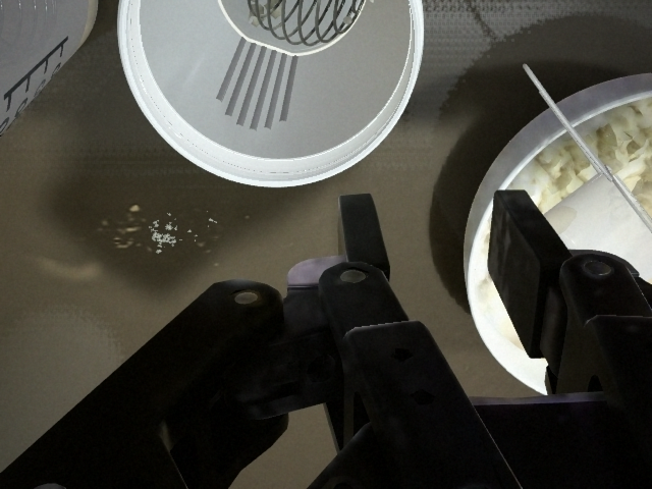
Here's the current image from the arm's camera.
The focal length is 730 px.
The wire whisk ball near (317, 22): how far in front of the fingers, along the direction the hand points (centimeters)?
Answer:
about 14.1 centimeters
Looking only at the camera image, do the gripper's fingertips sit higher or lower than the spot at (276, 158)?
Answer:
lower
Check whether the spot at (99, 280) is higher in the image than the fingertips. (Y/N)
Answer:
N
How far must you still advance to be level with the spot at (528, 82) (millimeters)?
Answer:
about 190 millimeters
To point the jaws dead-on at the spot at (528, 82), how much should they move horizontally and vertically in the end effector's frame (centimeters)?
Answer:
8.0 centimeters to the right and 1.5 centimeters down
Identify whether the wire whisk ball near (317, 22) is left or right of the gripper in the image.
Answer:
left
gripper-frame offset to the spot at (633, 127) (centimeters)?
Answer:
10.9 centimeters to the right, 2.0 centimeters down and 13.3 centimeters forward
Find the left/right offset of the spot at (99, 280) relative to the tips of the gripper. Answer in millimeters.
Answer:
143 millimeters to the left
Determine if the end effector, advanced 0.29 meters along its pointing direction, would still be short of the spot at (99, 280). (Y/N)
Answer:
N
